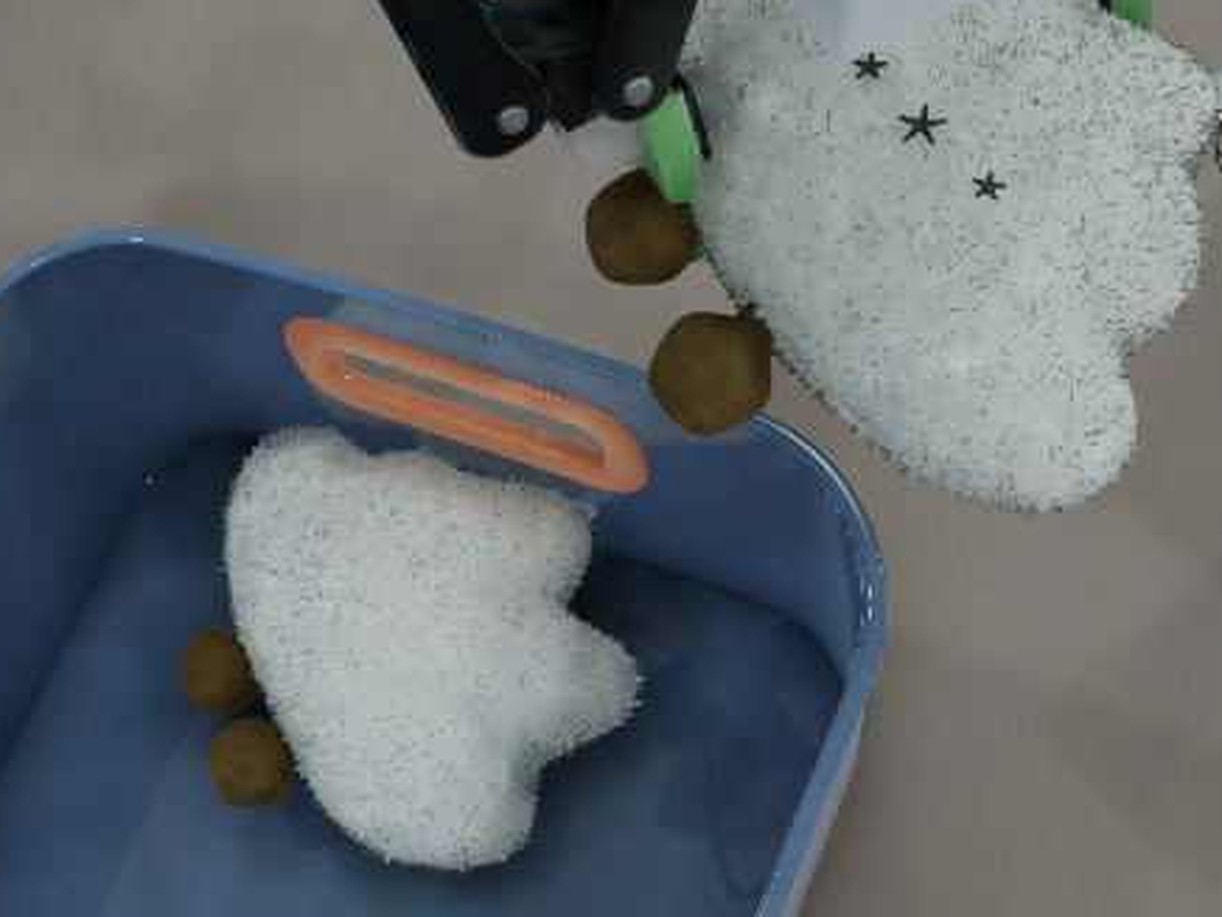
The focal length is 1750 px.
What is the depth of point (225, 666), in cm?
38.4
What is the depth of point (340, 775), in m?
0.361
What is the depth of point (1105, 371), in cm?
24.8
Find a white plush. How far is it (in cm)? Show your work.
Pixel: (430, 671)
Endpoints: (227, 596), (624, 723)
Apparent size = sqrt((624 - 227)^2 + (723 - 596)^2) = 417 px
Actual size: about 9.1 cm
Distance from the camera = focal length * actual size / apparent size = 1750 * 9.1 / 417 = 38.2 cm
